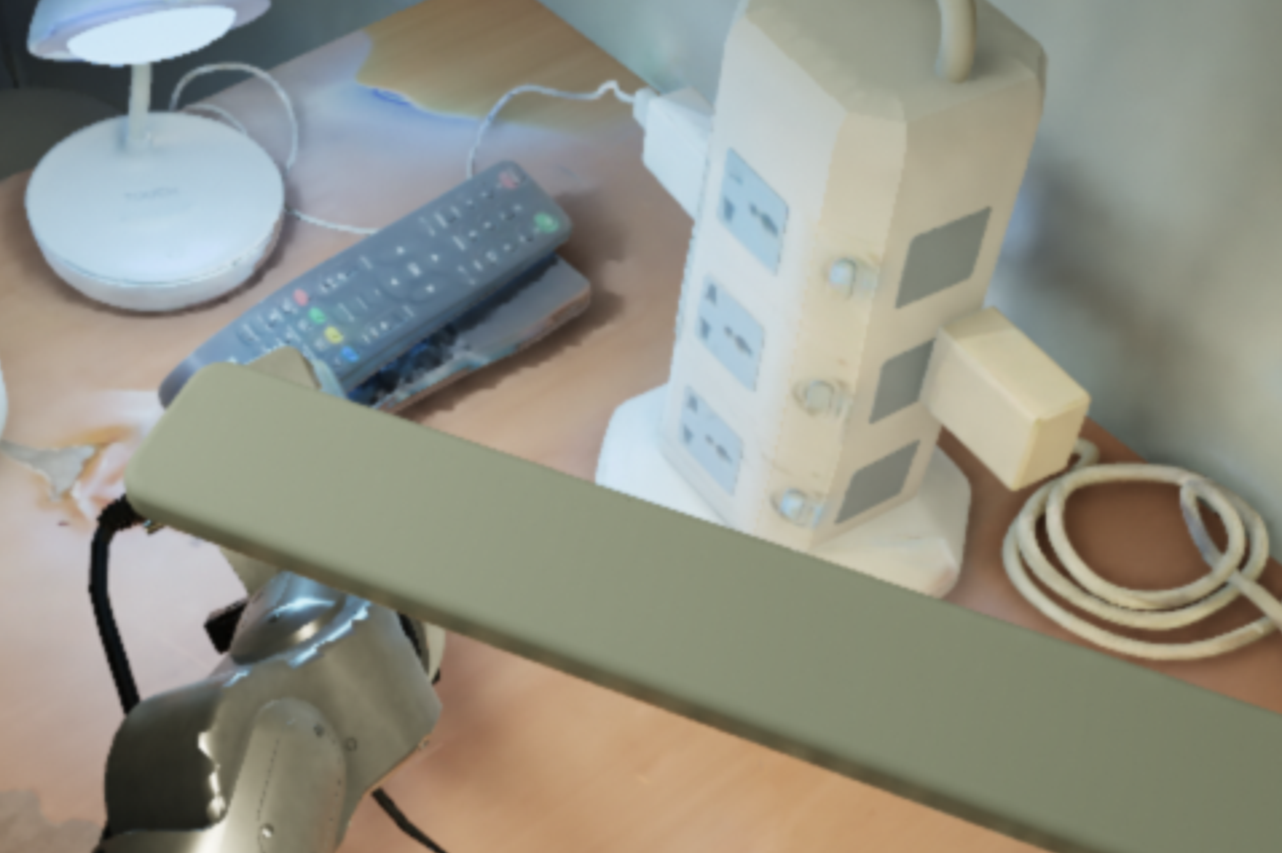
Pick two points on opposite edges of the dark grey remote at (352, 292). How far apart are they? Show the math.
Real span ≈ 5.4 cm
Edges: (329, 257), (396, 358)
Span in pixels = √((396 − 329)² + (358 − 257)²) = 121 px
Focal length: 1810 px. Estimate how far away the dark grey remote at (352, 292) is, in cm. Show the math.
Depth = focal length × real span / span in pixels = 1810 × 5.4 / 121 = 80.8 cm
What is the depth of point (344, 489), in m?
0.352
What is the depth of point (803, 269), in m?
0.608
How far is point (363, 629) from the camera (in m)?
0.497
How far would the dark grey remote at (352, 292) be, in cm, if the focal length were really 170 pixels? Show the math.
Depth = focal length × real span / span in pixels = 170 × 5.4 / 121 = 7.6 cm
